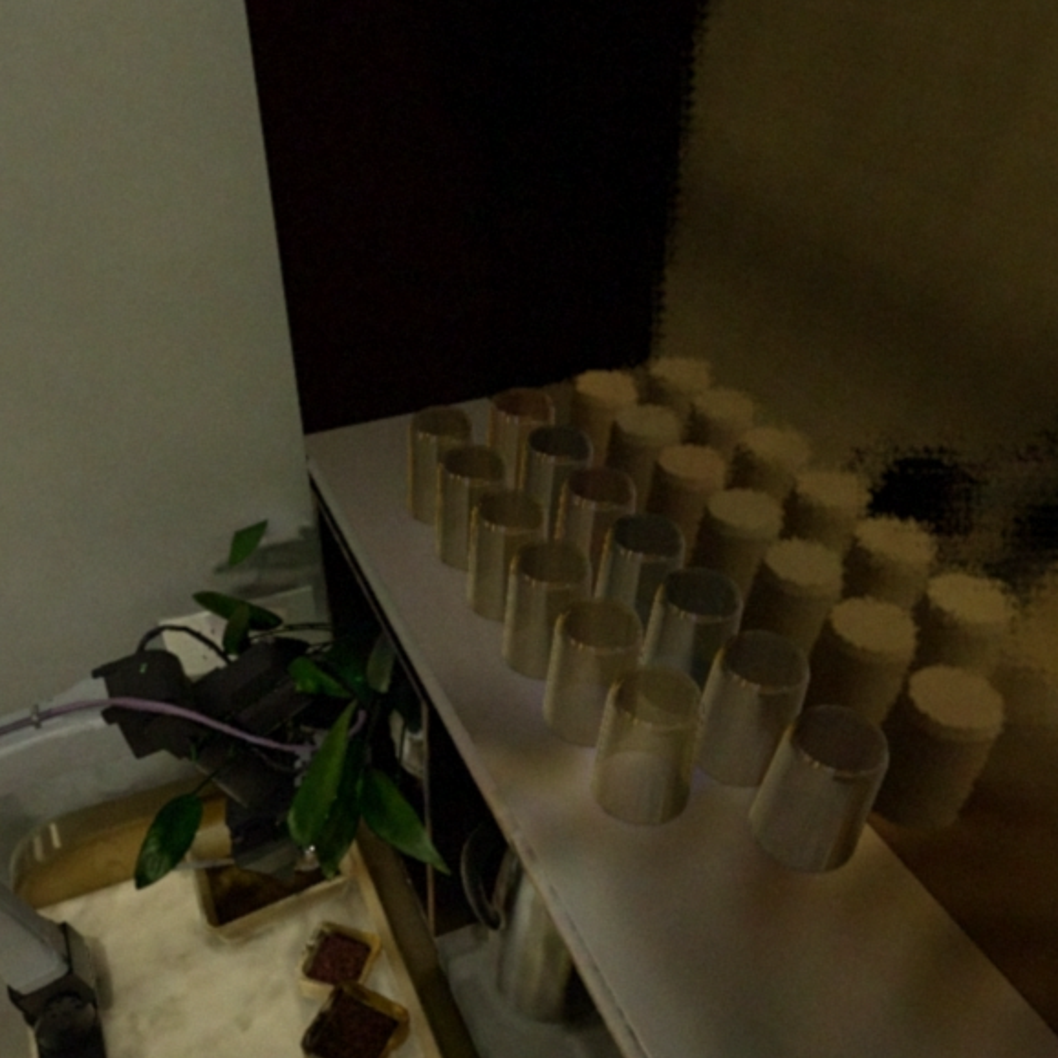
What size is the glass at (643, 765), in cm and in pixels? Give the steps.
Physical size ~ 10.5 cm
Edges: (631, 823), (666, 666)
Size in pixels = sqrt((666 - 631)**2 + (823 - 666)**2) = 161 px
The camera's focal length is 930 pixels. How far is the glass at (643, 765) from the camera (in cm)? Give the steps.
Depth = focal length * physical size / size in pixels = 930 * 10.5 / 161 = 60.7 cm
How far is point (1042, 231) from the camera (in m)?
0.390
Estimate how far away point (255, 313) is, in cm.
87.0
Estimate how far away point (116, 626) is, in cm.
103.6
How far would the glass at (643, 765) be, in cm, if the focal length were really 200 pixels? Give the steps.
Depth = focal length * physical size / size in pixels = 200 * 10.5 / 161 = 13.0 cm
